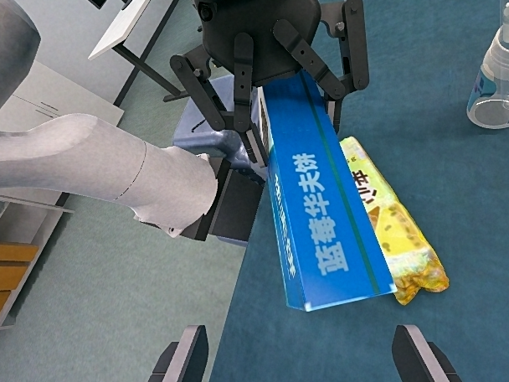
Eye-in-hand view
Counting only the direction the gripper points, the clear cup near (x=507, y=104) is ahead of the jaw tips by 15.8 cm.
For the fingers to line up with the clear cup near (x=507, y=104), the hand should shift 22.4 cm to the right.
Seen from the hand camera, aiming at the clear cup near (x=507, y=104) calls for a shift up.
